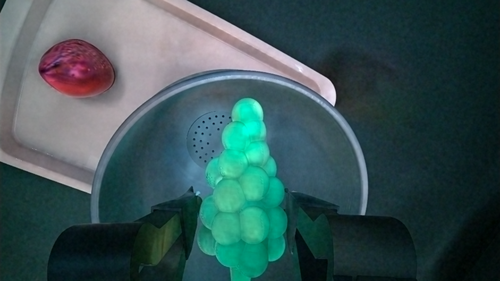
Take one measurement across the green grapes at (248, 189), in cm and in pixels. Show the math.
True size ≈ 3.4 cm
Edge pixels: (210, 186), (284, 193)
Size in pixels = sqrt((284 - 210)^2 + (193 - 186)^2) = 74 px
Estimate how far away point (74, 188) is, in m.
0.25
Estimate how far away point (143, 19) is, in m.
0.22
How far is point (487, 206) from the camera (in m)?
0.32
